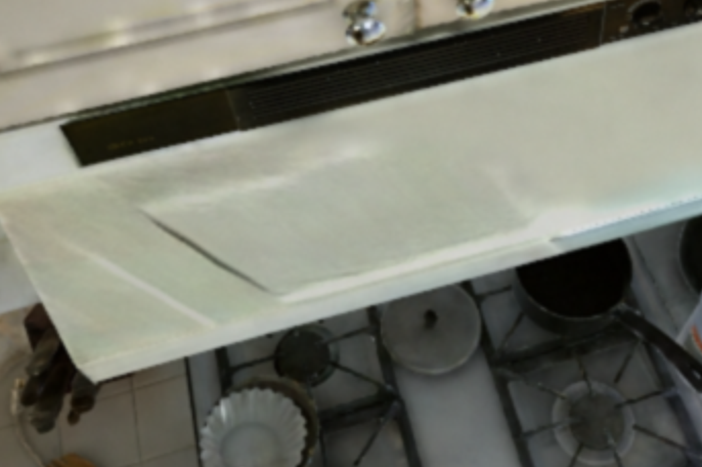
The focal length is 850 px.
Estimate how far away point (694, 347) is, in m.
1.20
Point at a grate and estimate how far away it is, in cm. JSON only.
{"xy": [365, 402], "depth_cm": 129.5}
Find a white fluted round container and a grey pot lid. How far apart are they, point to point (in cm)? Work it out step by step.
White fluted round container: at (267, 445), depth ≈ 123.2 cm
Grey pot lid: at (436, 341), depth ≈ 132.7 cm
Gap in the image plane ≈ 27.7 cm
Depth gap = 132.7 - 123.2 = 9.5 cm
Total distance = √(gap in the image plane² + depth gap²) = √(27.7² + 9.5²) = 29.3 cm
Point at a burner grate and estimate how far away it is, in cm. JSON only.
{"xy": [387, 412], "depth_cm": 126.8}
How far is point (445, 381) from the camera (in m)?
1.32
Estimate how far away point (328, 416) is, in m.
1.28
